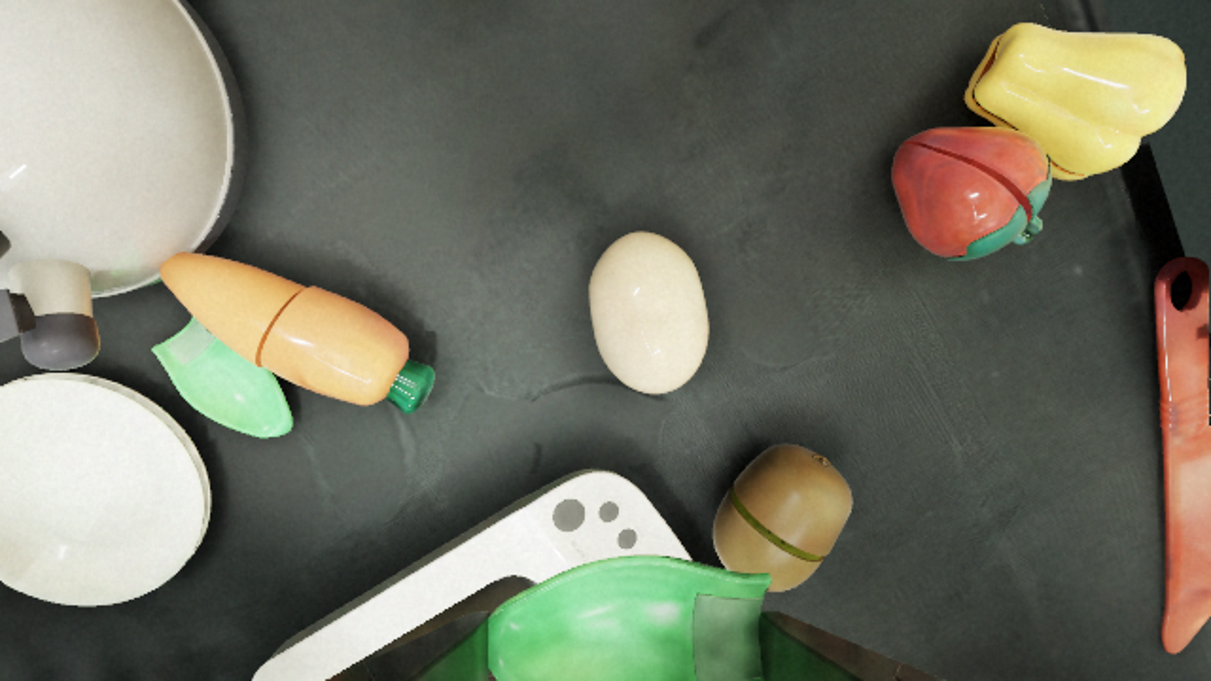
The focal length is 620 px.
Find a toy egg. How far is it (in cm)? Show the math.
Location: (642, 279)
Edge pixels: (635, 233), (662, 393)
Apparent size = √((662 - 635)² + (393 - 233)²) = 162 px
Real size ≈ 5.9 cm
Depth = focal length · real size / apparent size = 620 · 5.9 / 162 = 22.6 cm
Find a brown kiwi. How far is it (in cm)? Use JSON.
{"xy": [799, 506], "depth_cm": 23.5}
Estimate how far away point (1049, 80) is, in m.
0.21
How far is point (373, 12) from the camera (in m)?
0.23
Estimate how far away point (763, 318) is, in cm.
26.2
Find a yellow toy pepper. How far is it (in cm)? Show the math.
Location: (1041, 78)
Edge pixels: (1072, 171), (1085, 32)
Apparent size = √((1085 - 1072)² + (171 - 32)²) = 140 px
Real size ≈ 4.6 cm
Depth = focal length · real size / apparent size = 620 · 4.6 / 140 = 20.4 cm
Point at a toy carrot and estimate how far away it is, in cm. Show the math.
Location: (371, 369)
Edge pixels: (335, 398), (370, 310)
Apparent size = √((370 - 335)² + (398 - 310)²) = 95 px
Real size ≈ 3.4 cm
Depth = focal length · real size / apparent size = 620 · 3.4 / 95 = 22.2 cm
